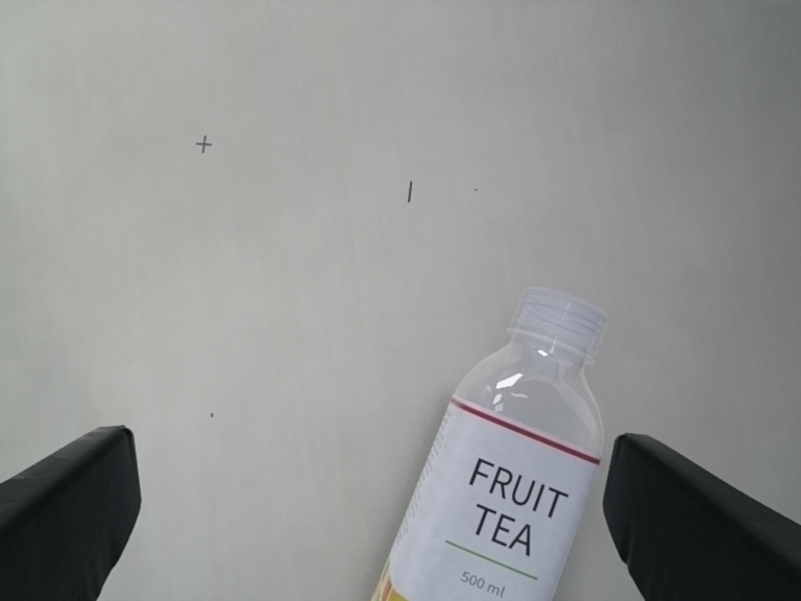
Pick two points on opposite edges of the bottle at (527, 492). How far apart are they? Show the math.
Physical size ≈ 6.4 cm
Opposite edges: (429, 454), (581, 514)
Size in pixels = √((581 - 429)² + (514 - 454)²) = 163 px
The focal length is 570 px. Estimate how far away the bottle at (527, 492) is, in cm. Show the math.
Distance = focal length · physical size / size in pixels = 570 · 6.4 / 163 = 22.4 cm
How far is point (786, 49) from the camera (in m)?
0.299
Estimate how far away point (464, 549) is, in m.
0.212
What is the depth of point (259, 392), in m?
0.277
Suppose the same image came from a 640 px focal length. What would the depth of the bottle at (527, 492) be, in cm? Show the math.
Distance = focal length · physical size / size in pixels = 640 · 6.4 / 163 = 25.1 cm
